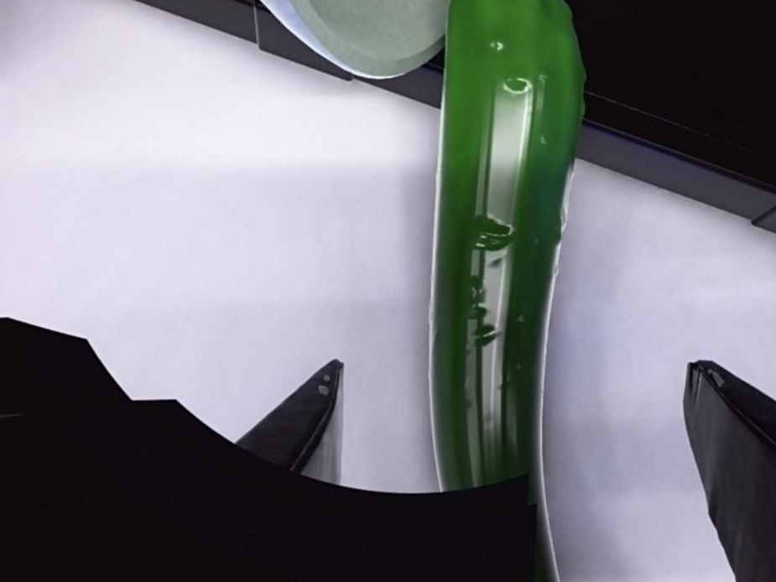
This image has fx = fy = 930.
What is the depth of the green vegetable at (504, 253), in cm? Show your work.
Real size ≈ 2.7 cm
Endpoints: (432, 249), (558, 256)
Apparent size = √((558 - 432)² + (256 - 249)²) = 126 px
Depth = focal length × real size / apparent size = 930 × 2.7 / 126 = 19.9 cm
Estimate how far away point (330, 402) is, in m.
0.126
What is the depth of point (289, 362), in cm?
21.4
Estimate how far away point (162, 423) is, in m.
0.017
